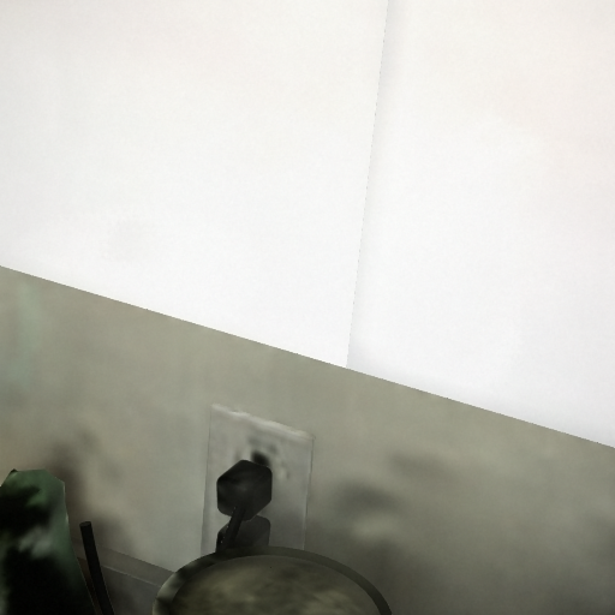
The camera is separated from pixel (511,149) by 18.1 in.
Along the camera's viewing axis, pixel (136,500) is 41.0 in out.
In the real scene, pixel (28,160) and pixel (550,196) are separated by 7.0 in, point to point.
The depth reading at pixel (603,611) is 36.4 in.
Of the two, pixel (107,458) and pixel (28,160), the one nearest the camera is pixel (28,160).
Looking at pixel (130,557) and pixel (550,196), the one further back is pixel (130,557).
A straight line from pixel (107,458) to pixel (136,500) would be 1.3 in long.
